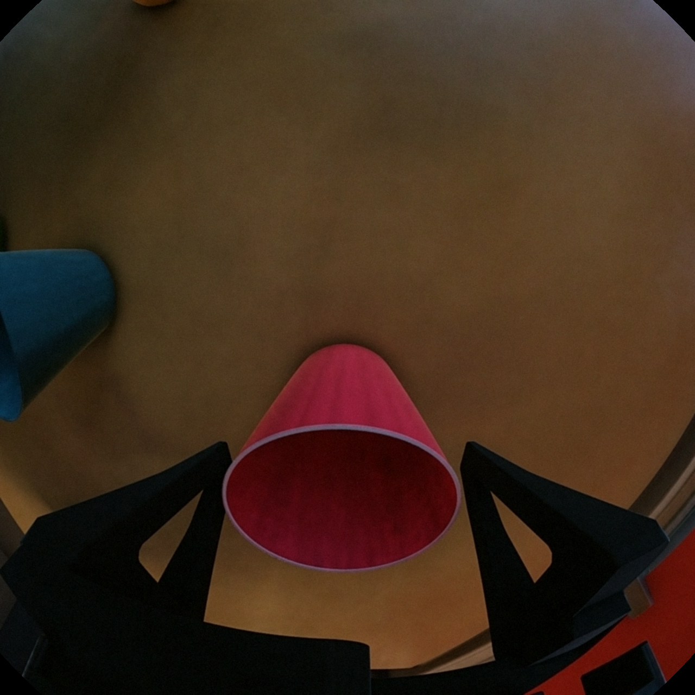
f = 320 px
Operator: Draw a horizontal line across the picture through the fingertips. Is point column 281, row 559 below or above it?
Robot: below
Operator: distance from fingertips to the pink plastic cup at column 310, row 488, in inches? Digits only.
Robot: 1.7
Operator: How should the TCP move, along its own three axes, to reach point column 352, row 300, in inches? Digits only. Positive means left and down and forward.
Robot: [-0.1, -1.7, 2.5]
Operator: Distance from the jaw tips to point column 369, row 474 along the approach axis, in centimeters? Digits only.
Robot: 2.6
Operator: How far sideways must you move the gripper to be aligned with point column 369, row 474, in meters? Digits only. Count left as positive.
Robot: -0.011
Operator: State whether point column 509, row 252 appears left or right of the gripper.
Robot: right
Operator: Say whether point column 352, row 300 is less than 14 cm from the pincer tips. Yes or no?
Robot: yes
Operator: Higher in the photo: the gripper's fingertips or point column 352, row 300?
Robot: point column 352, row 300
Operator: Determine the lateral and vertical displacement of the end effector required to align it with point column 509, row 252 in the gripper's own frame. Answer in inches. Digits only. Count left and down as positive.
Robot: [-3.2, -2.8]
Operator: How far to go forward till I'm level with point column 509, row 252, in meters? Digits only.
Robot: 0.062
